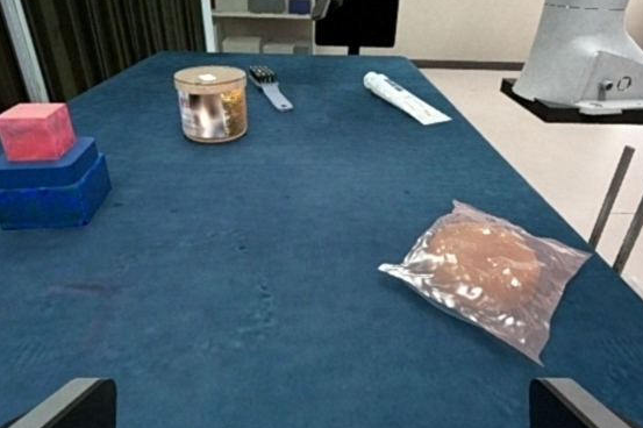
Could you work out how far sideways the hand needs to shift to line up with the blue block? For the blue block: 229 mm to the left.
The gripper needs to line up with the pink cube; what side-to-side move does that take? It comes to 231 mm to the left.
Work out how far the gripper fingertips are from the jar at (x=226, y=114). It measures 422 mm.
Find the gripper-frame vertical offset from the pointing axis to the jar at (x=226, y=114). Shift 129 mm up.
